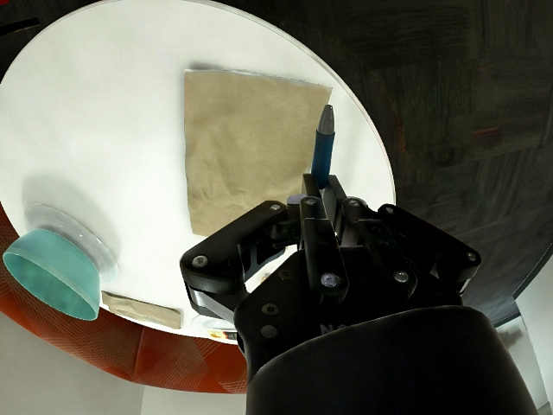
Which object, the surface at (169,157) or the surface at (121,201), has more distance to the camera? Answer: The surface at (121,201) is more distant.
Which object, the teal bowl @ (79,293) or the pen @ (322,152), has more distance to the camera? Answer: The teal bowl is more distant.
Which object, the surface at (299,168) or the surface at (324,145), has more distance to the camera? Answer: The surface at (299,168) is more distant.
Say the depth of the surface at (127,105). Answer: I'd estimate 17.4 centimetres.
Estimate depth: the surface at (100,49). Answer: I'd say 13.9 centimetres.
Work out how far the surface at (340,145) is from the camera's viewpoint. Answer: Roughly 20.5 centimetres.
